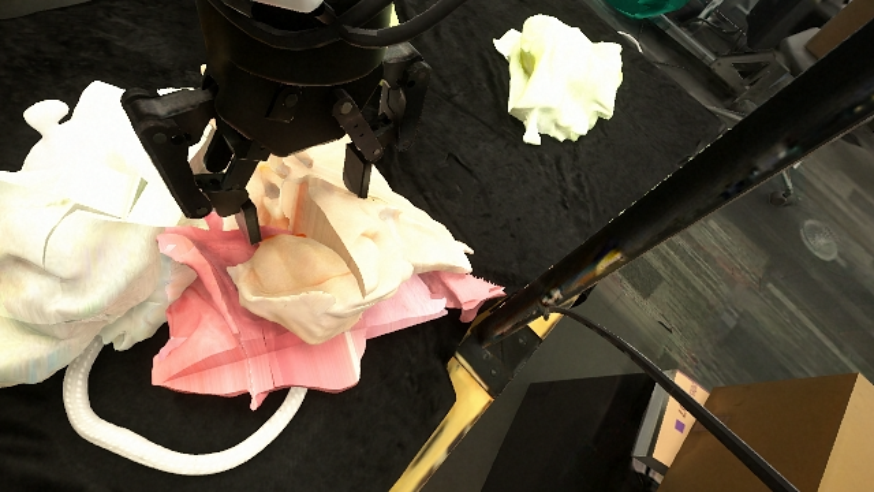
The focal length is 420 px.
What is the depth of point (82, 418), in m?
0.285
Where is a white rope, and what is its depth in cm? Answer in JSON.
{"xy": [156, 454], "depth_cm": 28.3}
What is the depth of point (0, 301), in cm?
22.6
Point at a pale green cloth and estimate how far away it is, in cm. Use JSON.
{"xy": [570, 71], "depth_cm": 51.9}
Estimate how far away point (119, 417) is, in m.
0.299
